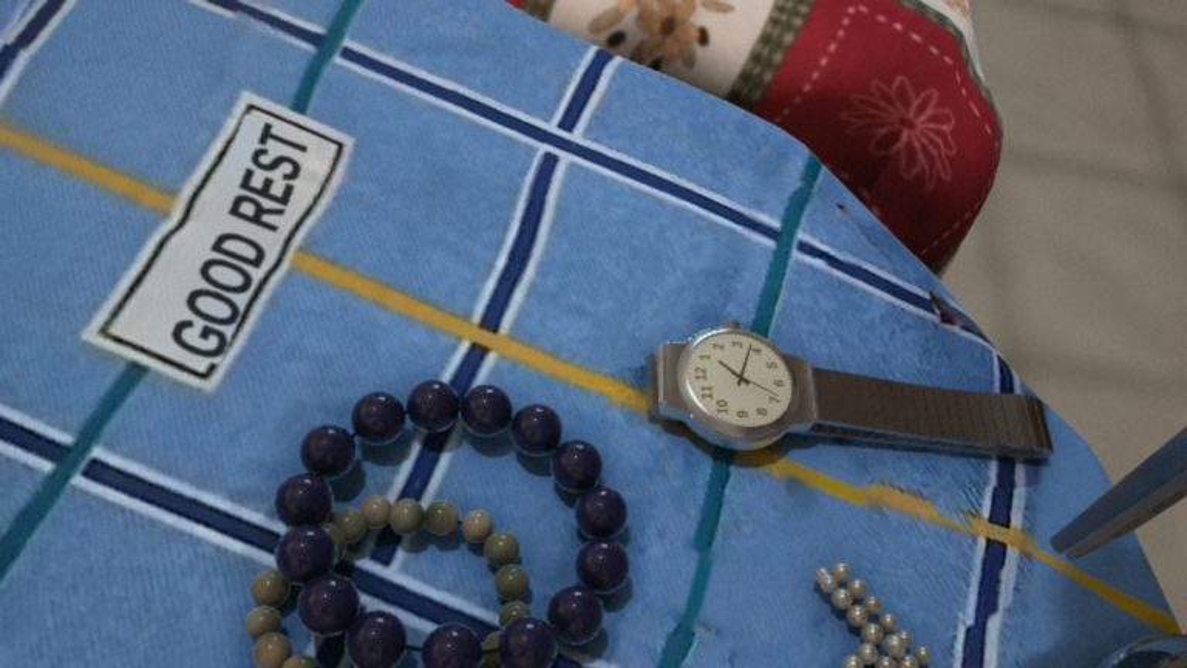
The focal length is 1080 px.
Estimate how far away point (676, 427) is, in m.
0.32
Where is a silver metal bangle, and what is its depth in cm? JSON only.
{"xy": [1166, 642], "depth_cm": 29.7}
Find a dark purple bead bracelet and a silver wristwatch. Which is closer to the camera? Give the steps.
Dark purple bead bracelet: pixel (334, 458), depth ≈ 27.2 cm
Silver wristwatch: pixel (713, 382), depth ≈ 30.9 cm
Depths: 27.2 < 30.9
Closer to the camera: dark purple bead bracelet
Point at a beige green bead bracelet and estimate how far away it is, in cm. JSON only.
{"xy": [351, 526], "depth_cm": 26.7}
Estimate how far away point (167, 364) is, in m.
0.29
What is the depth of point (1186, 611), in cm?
102.2
